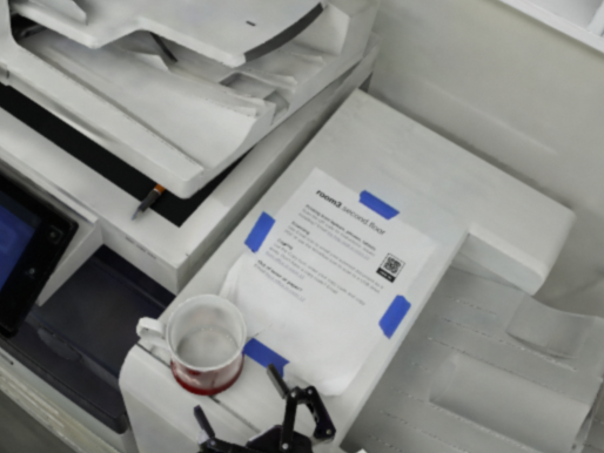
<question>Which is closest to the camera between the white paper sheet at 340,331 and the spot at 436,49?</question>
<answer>The white paper sheet at 340,331</answer>
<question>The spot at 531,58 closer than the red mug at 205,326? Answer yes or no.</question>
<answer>No</answer>
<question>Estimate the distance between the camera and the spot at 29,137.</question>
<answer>Approx. 1074 millimetres</answer>
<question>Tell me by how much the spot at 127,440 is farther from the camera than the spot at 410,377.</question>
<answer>Approx. 219 millimetres</answer>
